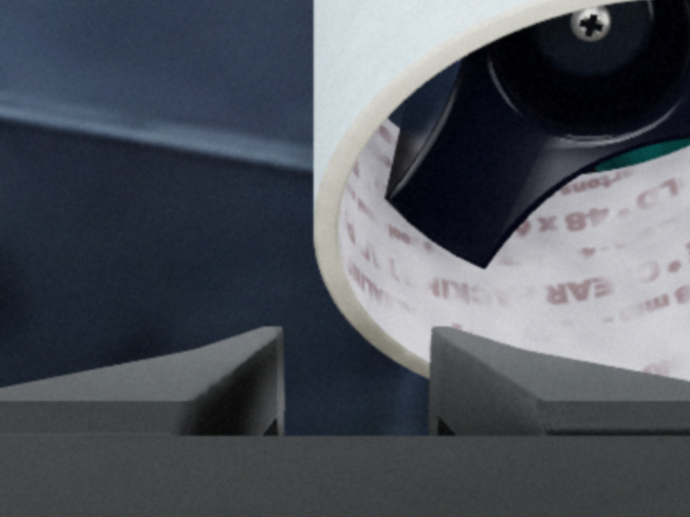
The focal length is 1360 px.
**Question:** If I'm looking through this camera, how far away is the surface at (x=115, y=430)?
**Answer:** Estimated at 3.8 inches.

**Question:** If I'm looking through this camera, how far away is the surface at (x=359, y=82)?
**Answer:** Estimated at 6.7 inches.

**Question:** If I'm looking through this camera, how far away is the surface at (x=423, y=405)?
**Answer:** Estimated at 11.9 inches.

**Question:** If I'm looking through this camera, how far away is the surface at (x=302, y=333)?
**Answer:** Estimated at 11.7 inches.

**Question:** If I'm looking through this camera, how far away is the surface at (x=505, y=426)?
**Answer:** Estimated at 4.5 inches.

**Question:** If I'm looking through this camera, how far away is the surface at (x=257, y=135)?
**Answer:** Estimated at 10.9 inches.

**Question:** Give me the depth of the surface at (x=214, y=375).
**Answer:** Around 4.6 inches.

